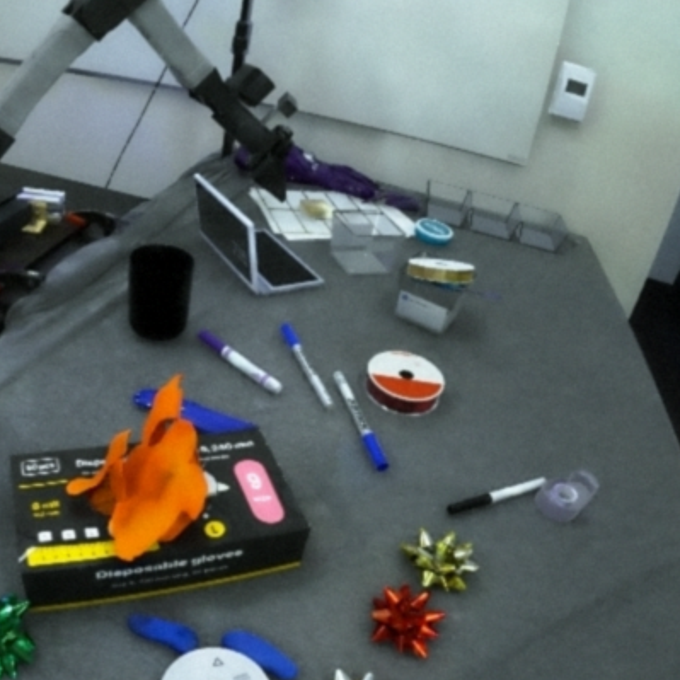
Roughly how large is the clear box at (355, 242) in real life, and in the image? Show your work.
Physical size ≈ 12.3 cm
Edges: (330, 242), (401, 242)
Apparent size = 401 - 330 = 71 px
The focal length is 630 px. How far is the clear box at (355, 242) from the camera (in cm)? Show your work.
Depth = focal length · physical size / apparent size = 630 · 12.3 / 71 = 109.1 cm
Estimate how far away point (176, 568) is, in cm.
46.0
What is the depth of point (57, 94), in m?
1.613
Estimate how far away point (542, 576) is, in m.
0.535
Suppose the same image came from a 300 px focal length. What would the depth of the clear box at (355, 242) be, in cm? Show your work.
Depth = focal length · physical size / apparent size = 300 · 12.3 / 71 = 52.0 cm
